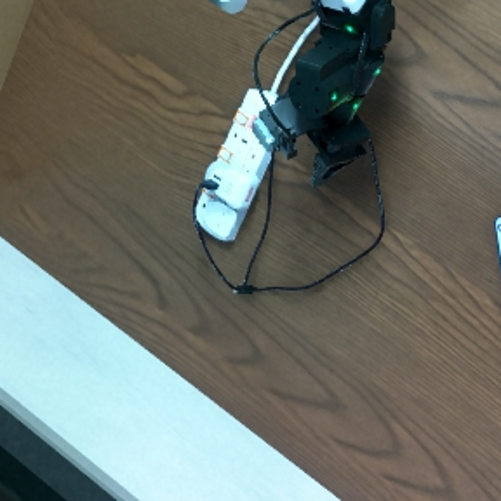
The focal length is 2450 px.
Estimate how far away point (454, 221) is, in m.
3.092
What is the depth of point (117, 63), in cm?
338.0
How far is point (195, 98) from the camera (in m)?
3.309
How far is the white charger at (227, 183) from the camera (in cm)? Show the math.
Physical size ≈ 7.2 cm
Endpoints: (205, 174), (253, 195)
Apparent size = √((253 - 205)² + (195 - 174)²) = 52 px
Depth = focal length · physical size / apparent size = 2450 · 7.2 / 52 = 339.2 cm
